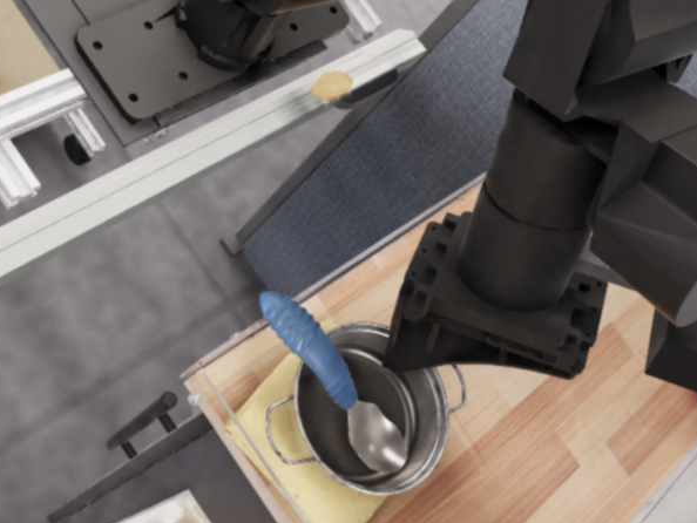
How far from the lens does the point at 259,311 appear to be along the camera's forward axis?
1248 mm

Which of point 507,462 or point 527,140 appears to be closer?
point 527,140

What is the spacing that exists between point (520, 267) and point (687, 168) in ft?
0.333

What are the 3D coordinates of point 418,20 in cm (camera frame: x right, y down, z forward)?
(11.7, -41.2, 160.1)

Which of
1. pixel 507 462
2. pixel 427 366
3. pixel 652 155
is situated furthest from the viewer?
pixel 507 462

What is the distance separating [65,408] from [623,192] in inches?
33.45

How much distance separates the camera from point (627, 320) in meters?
0.707

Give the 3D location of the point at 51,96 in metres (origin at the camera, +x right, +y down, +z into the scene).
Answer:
(-0.181, -0.100, 0.549)

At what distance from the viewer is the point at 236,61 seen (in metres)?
0.600

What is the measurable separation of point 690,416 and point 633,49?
1.402ft

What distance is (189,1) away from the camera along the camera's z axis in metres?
0.585

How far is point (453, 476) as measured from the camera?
1.916ft

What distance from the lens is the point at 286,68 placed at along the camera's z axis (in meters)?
0.638

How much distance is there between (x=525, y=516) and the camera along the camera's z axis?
1.964ft

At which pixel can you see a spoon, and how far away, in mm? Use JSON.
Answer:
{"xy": [391, 457], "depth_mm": 542}

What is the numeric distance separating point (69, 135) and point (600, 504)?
0.829 m

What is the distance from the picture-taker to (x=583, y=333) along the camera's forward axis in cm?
47.1

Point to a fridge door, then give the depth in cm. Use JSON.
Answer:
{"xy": [155, 452], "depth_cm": 64.8}
